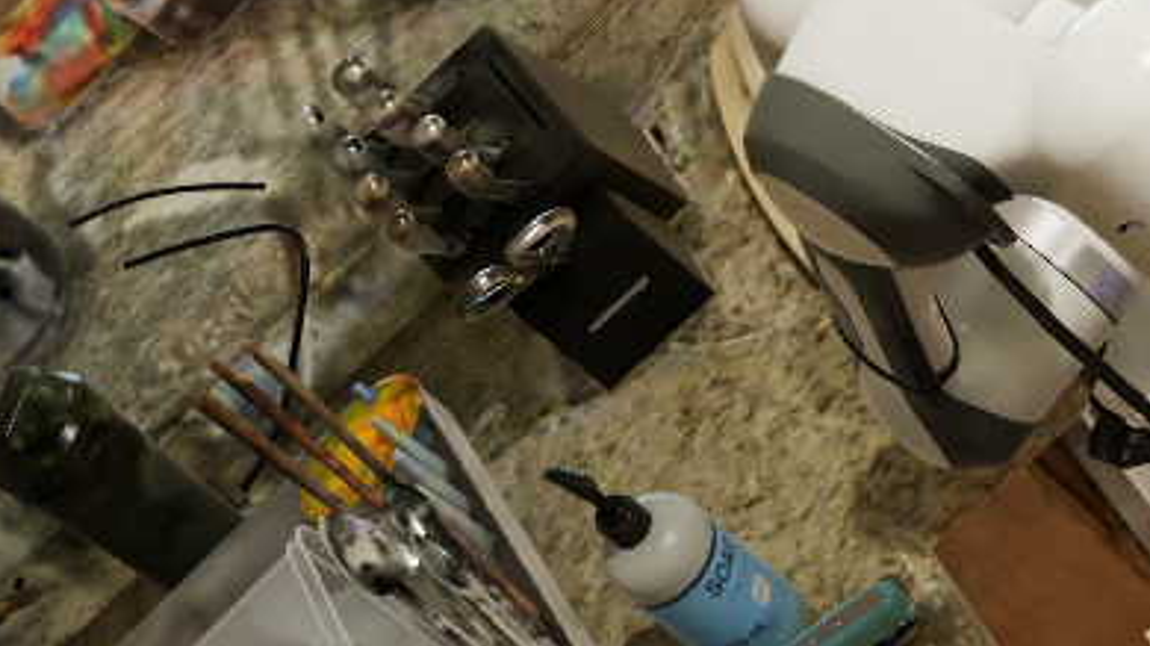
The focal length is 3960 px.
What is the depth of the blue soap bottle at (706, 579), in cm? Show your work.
Actual size ≈ 6.6 cm
Opposite edges: (666, 628), (739, 540)
Size in pixels = √((739 − 666)² + (628 − 540)²) = 114 px
Depth = focal length × actual size ÷ size in pixels = 3960 × 6.6 ÷ 114 = 229.3 cm
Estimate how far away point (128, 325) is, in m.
2.724
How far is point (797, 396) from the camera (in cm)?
242.8
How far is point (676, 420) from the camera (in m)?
2.489
